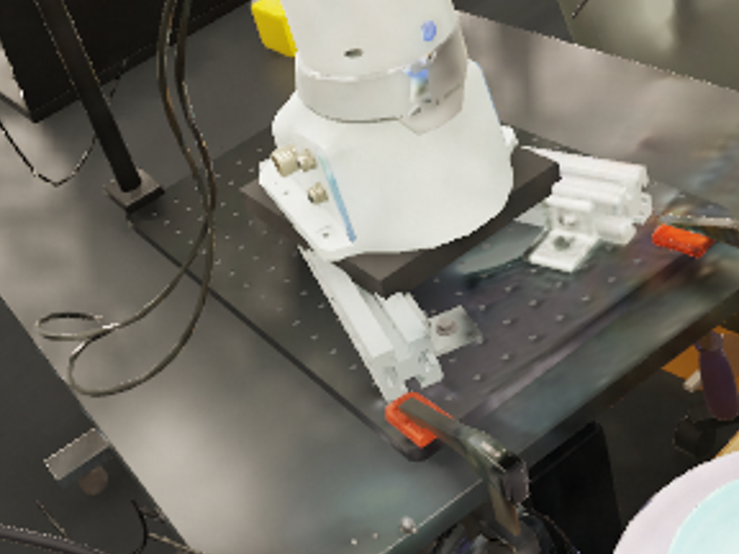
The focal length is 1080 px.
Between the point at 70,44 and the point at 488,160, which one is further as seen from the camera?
the point at 70,44

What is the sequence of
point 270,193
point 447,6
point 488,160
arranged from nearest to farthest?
point 447,6
point 488,160
point 270,193

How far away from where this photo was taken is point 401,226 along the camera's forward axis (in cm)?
78.5

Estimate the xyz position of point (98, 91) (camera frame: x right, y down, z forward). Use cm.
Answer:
(-24.8, -17.1, 96.6)

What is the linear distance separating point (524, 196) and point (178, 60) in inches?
14.25

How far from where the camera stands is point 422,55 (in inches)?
28.39

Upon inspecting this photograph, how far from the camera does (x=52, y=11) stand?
2.979ft

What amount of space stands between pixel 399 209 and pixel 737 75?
31.85 inches

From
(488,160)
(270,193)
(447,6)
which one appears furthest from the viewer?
(270,193)

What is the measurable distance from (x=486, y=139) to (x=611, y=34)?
66.9 cm

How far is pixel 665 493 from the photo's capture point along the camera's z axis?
71.2 cm

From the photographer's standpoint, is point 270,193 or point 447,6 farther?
point 270,193

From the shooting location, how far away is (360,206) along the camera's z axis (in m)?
0.780

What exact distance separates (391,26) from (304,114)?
0.386ft

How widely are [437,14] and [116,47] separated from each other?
2.309 feet

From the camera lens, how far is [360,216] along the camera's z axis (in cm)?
78.5

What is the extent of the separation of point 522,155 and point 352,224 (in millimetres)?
151

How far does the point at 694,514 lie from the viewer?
67.6 centimetres

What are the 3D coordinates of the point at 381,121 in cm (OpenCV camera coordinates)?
(0.7, -10.6, 73.9)

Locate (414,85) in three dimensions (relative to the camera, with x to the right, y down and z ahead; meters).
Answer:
(0.029, -0.127, 0.725)

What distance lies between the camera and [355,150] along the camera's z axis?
2.482 feet

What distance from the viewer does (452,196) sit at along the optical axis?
780 mm
